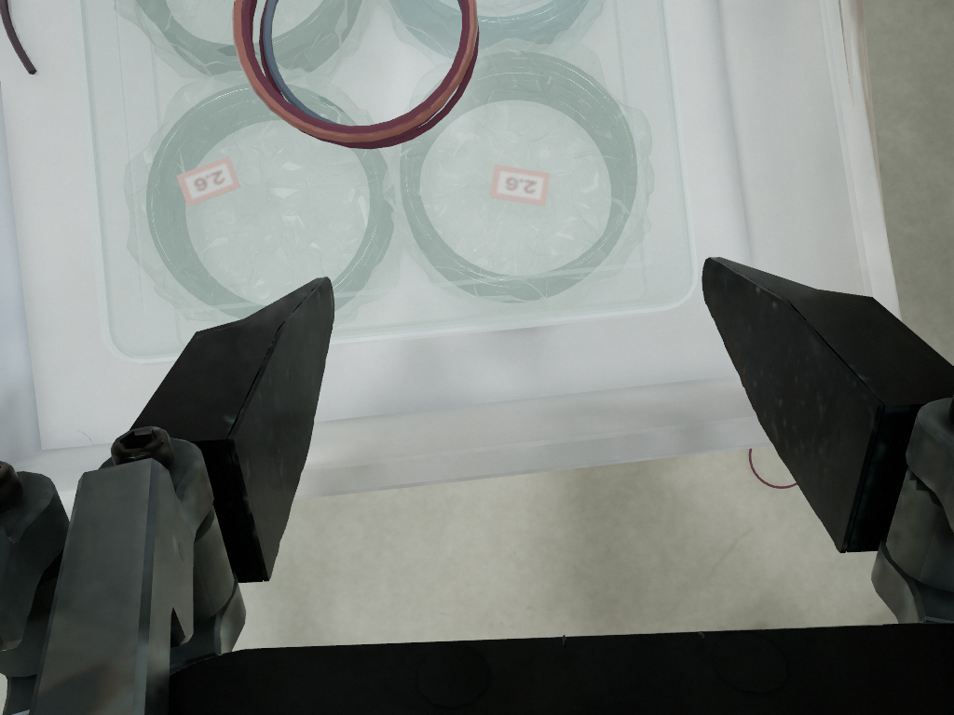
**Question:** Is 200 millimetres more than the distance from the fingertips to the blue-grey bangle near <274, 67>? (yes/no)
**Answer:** yes

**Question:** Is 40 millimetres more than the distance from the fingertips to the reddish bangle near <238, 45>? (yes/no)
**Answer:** no

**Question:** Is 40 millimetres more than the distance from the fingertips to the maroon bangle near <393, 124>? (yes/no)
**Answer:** no

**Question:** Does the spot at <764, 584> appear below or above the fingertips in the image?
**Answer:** below

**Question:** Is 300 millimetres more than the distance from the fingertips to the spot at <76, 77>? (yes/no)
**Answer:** yes

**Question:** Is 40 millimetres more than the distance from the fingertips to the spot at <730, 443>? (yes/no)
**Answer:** no

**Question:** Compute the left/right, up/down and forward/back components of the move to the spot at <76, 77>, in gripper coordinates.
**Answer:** 121 millimetres left; 19 millimetres up; 104 millimetres forward

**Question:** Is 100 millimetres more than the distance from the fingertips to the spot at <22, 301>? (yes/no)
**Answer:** no

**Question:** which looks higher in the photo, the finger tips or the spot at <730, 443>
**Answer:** the finger tips

